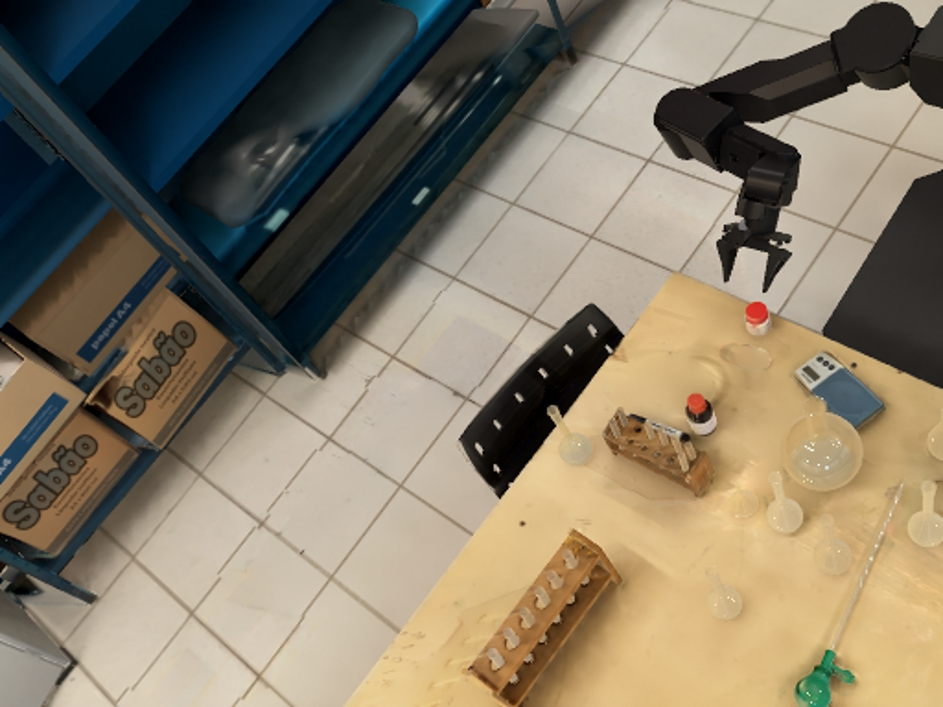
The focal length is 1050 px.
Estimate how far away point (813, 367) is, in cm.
184.6
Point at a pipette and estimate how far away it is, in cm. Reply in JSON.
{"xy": [818, 678], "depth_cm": 156.1}
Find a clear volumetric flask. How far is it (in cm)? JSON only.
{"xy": [577, 446], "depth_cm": 187.5}
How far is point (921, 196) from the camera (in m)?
2.58
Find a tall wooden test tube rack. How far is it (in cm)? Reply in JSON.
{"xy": [481, 671], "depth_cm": 162.5}
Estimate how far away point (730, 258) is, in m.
1.84
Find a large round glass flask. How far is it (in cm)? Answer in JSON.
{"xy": [837, 450], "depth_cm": 166.1}
